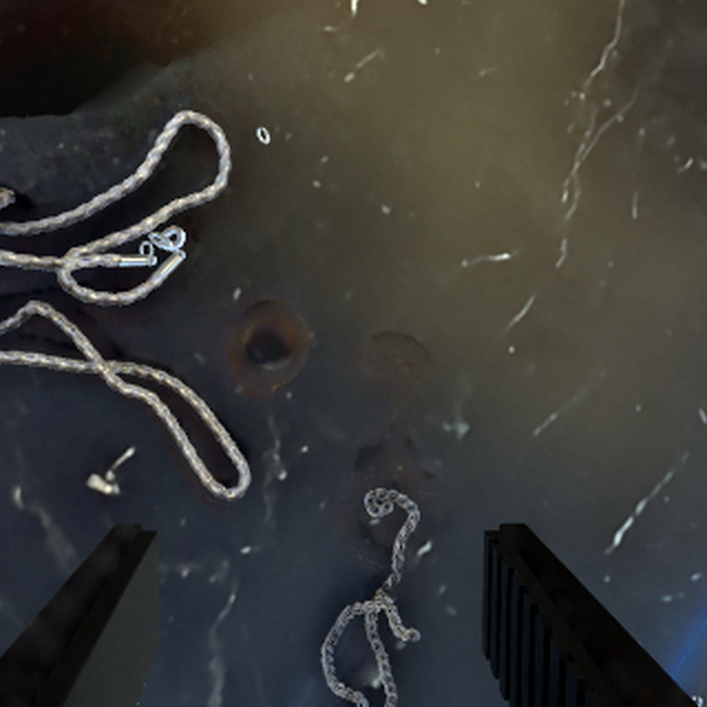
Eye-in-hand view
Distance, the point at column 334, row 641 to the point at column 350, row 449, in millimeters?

51 mm.

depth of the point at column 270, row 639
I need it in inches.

6.4 in.

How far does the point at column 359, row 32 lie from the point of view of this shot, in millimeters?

134 mm.

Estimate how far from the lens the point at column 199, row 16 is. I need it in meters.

0.129 m.

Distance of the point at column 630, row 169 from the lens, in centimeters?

14.7 cm.

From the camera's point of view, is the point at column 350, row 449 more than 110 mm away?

Yes.

